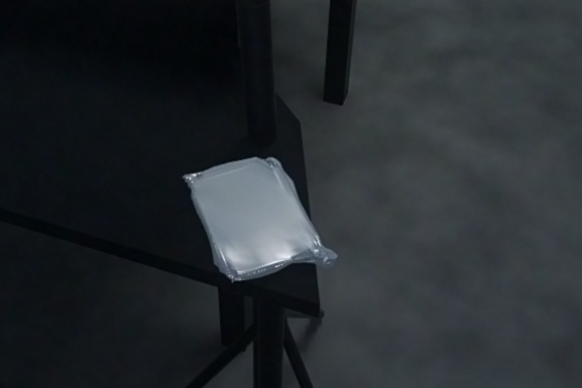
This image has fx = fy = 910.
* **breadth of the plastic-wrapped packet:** 3.3 inches
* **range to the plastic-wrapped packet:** 29.1 inches
